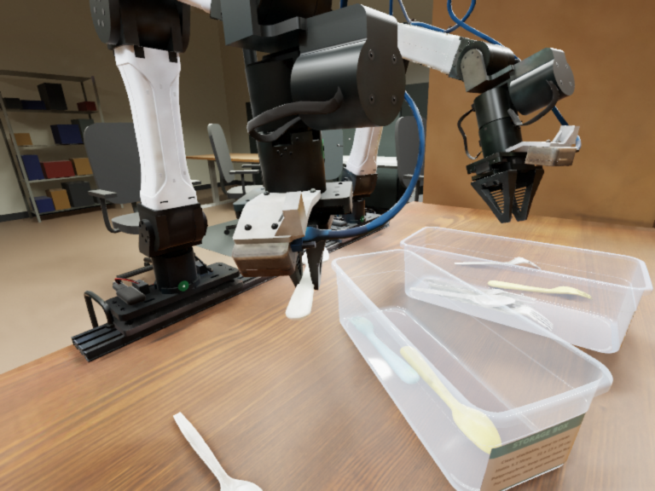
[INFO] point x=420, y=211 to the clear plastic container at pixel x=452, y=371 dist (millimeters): 846
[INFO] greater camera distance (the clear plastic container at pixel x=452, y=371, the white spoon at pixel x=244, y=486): clear plastic container
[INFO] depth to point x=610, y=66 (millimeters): 880
